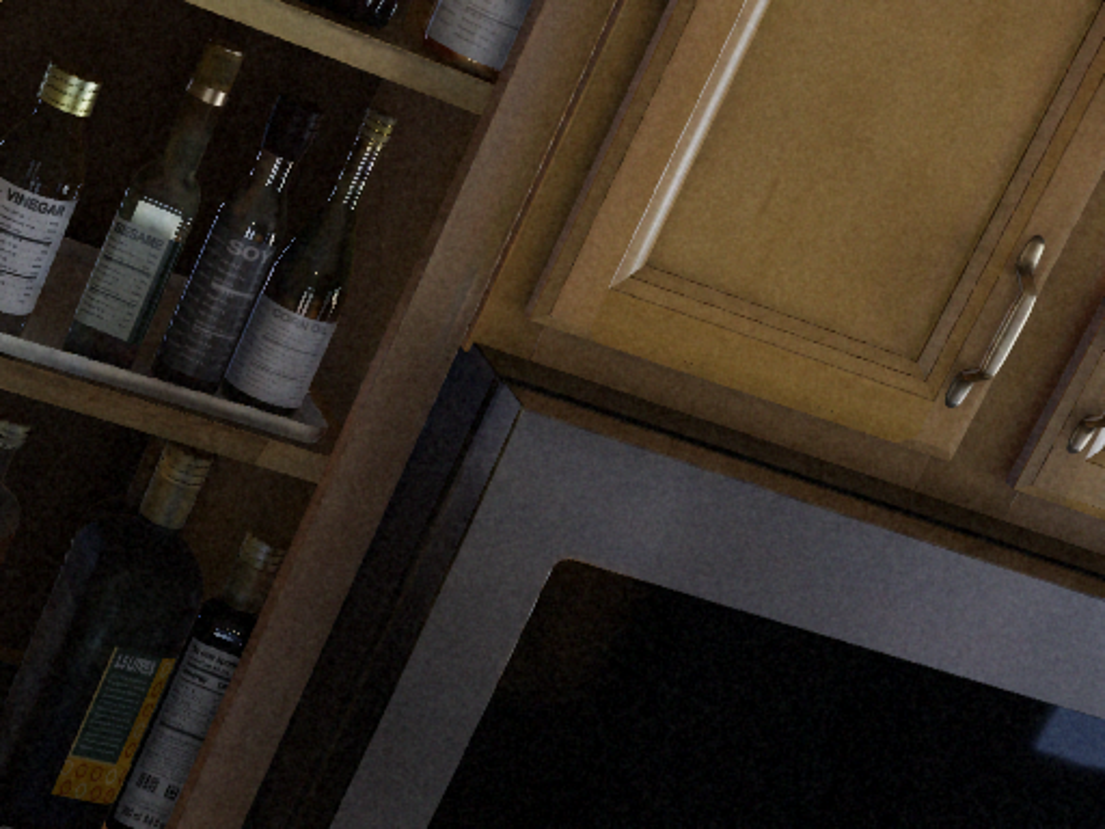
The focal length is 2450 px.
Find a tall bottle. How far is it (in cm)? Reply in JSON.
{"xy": [119, 283], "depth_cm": 147.4}
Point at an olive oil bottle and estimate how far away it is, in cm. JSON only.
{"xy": [137, 642], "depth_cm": 155.5}
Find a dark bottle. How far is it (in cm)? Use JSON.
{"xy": [227, 299], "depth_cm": 149.7}
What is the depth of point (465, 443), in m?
1.48
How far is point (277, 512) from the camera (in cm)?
166.7
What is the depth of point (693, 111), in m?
1.47
